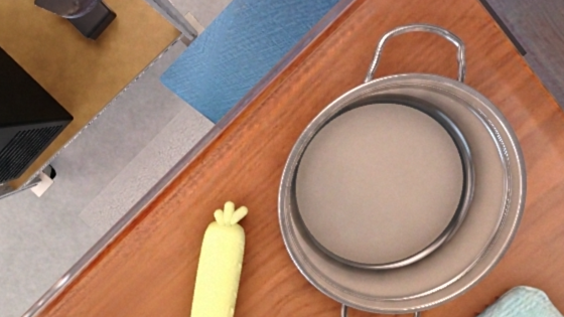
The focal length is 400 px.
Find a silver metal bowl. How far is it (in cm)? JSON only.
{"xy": [379, 236], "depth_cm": 19.5}
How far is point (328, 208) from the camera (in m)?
0.192
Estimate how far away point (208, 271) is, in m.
0.185
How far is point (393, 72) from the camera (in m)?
0.179
